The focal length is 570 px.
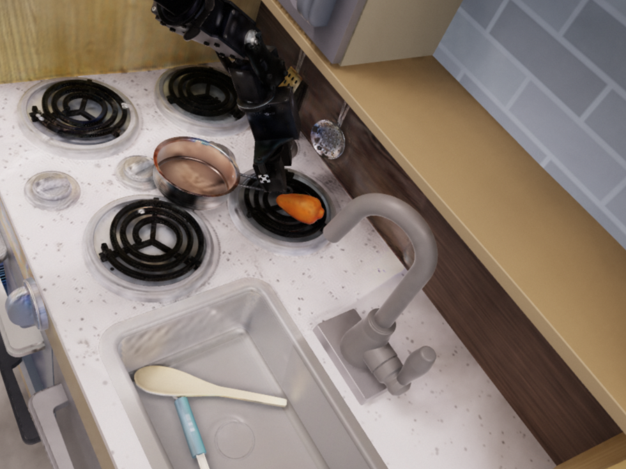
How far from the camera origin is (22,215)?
1.886 feet

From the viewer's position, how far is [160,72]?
0.781m

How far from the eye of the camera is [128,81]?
2.456ft

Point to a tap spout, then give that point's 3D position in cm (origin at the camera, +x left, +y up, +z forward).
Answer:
(386, 203), at (-5.9, 2.5, 45.8)

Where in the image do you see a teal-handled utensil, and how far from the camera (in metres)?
[185,414], 0.557 metres

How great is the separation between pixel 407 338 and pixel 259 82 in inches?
12.42

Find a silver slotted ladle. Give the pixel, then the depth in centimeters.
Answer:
[314, 135], 73.3 centimeters

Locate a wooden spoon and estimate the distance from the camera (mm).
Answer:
(162,381), 576 mm

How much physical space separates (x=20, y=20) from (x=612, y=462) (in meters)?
0.710

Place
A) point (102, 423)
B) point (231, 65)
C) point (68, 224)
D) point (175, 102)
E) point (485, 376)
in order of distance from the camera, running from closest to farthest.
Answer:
point (102, 423), point (231, 65), point (68, 224), point (485, 376), point (175, 102)

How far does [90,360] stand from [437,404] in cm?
34.2

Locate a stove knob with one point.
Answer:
(52, 190)

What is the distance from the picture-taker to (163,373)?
58.1cm

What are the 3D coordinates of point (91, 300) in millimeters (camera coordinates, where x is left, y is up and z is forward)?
(210, -62, 541)

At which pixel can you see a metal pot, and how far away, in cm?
[198, 180], 66.6 cm

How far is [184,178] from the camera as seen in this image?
2.156ft

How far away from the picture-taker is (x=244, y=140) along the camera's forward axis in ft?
2.455

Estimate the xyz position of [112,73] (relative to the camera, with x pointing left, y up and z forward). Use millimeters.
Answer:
(263, 211, 748)

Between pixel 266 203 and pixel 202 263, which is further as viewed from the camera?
pixel 266 203

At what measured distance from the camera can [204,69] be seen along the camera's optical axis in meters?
0.785

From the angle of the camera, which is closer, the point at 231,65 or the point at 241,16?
the point at 241,16

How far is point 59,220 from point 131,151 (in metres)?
0.131

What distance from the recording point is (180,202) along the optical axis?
619 millimetres
